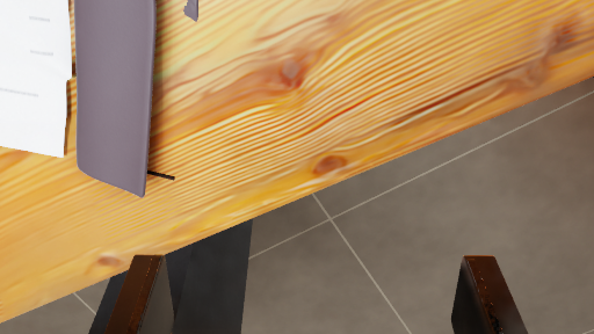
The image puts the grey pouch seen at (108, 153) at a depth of 32.4 cm.
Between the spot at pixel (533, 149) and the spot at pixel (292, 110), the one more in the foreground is the spot at pixel (292, 110).
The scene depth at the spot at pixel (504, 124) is 113.5 cm.
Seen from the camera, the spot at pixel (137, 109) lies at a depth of 30.6 cm.
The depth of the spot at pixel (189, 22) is 30.4 cm.
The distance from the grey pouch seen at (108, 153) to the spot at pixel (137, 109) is 3.5 cm.
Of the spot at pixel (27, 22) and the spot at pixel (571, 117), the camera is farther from the spot at pixel (571, 117).
